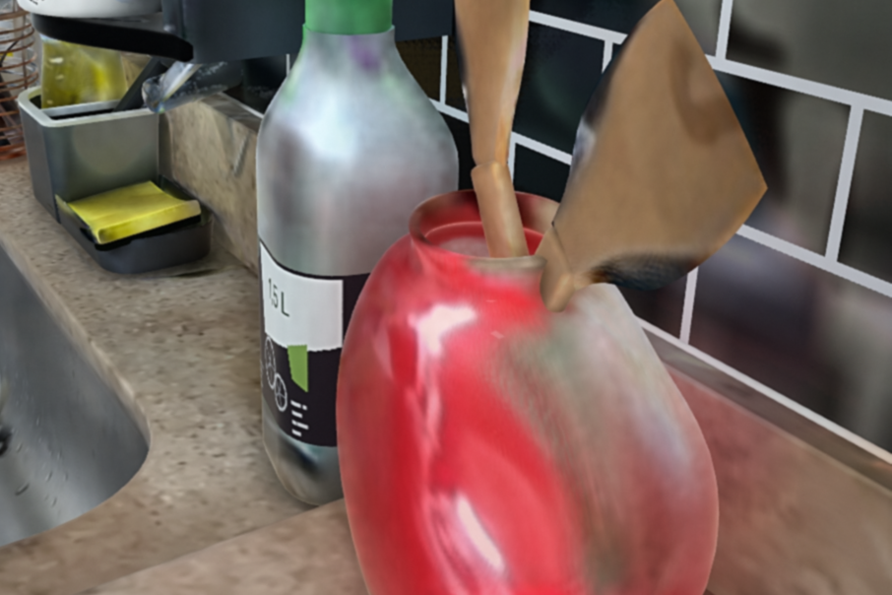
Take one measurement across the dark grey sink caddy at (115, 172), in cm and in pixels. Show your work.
True size ≈ 9.5 cm
Opposite edges: (47, 210), (158, 149)
Size in pixels = √((158 - 47)² + (210 - 149)²) = 127 px
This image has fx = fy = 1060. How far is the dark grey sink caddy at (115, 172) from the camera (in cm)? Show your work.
Depth = focal length · true size / size in pixels = 1060 · 9.5 / 127 = 79.3 cm
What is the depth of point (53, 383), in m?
0.707
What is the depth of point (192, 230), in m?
0.718
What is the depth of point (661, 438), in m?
0.328
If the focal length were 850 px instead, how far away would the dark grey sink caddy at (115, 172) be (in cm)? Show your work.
Depth = focal length · true size / size in pixels = 850 · 9.5 / 127 = 63.6 cm
